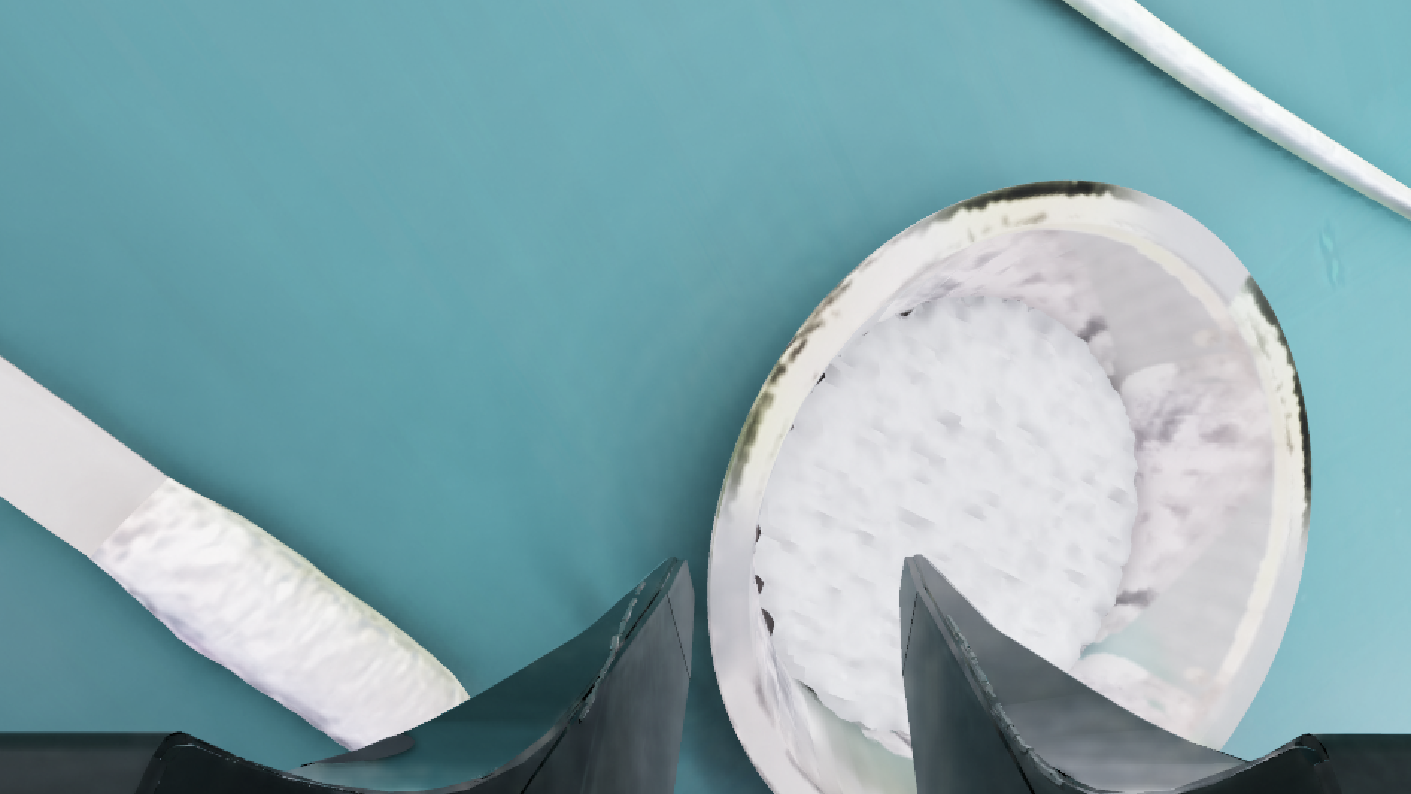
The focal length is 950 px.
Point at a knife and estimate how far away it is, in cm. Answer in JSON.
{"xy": [230, 564], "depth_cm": 15.3}
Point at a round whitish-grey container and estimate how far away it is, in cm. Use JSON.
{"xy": [1114, 288], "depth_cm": 19.4}
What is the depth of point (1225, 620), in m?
0.216
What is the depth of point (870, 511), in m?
0.199
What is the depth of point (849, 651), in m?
0.204
